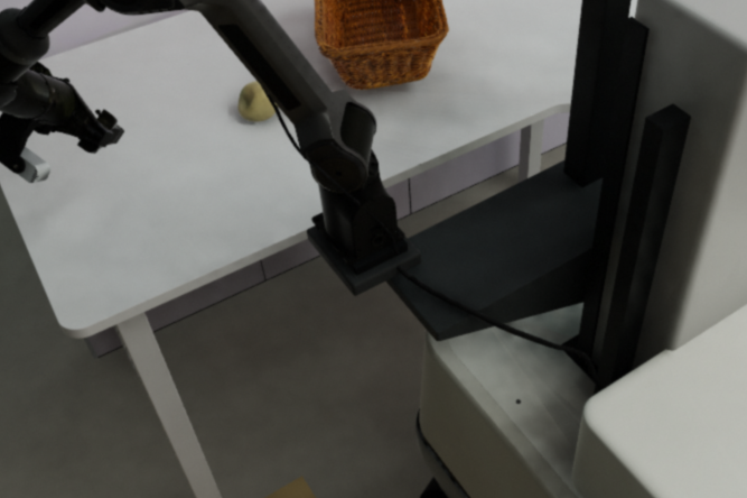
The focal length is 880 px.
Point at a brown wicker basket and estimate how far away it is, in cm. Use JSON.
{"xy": [400, 37], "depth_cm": 139.7}
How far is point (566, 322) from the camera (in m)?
1.27
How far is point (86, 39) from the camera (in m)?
1.48
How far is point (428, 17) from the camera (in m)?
1.36
